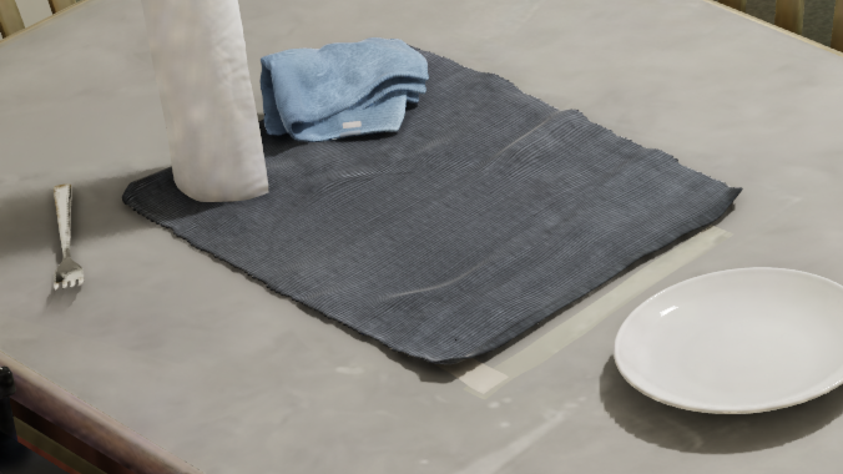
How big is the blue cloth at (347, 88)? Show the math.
Actual size ≈ 14.4 cm
Opposite edges: (262, 101), (430, 77)
Apparent size = √((430 − 262)² + (101 − 77)²) = 170 px
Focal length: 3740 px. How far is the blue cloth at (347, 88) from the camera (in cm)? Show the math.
Distance = focal length × actual size ÷ apparent size = 3740 × 14.4 ÷ 170 = 316.8 cm
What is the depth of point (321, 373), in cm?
287.4
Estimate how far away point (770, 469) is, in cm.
270.3
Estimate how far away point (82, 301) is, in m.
3.000
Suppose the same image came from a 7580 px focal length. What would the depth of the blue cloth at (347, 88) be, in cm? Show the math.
Distance = focal length × actual size ÷ apparent size = 7580 × 14.4 ÷ 170 = 642.1 cm
